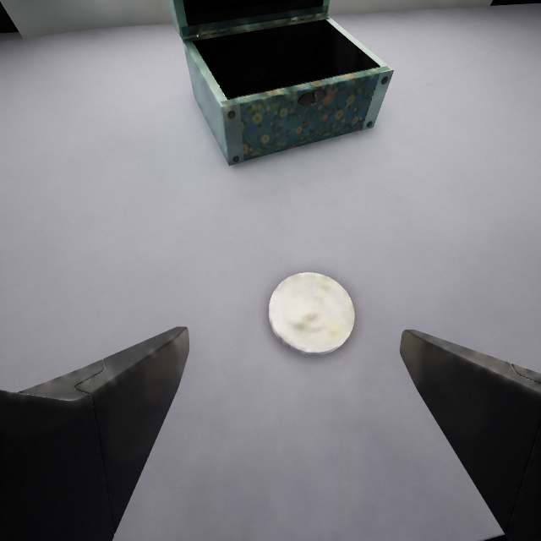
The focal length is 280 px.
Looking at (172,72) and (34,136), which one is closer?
(34,136)

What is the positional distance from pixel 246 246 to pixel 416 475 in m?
0.175

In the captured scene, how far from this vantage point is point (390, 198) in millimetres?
250

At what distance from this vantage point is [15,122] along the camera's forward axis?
11.46 inches

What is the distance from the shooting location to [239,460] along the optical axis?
0.152 meters

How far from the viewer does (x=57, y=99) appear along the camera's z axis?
312 mm

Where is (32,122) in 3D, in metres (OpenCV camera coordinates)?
(-0.246, -0.153, 0.292)

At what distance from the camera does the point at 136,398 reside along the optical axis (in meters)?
0.071

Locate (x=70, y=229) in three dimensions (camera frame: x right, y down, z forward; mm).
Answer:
(-160, -33, 225)

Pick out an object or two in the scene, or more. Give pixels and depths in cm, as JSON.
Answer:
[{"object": "teal patterned box", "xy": [249, 74], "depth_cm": 31.3}]

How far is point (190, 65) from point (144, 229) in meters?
0.174

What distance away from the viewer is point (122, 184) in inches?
9.87

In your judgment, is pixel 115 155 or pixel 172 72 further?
pixel 172 72

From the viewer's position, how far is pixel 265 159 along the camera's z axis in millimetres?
271

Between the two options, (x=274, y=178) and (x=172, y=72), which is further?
(x=172, y=72)

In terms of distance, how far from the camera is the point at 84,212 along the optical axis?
0.768 ft

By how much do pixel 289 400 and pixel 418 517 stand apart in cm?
8.3

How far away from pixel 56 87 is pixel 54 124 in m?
0.072
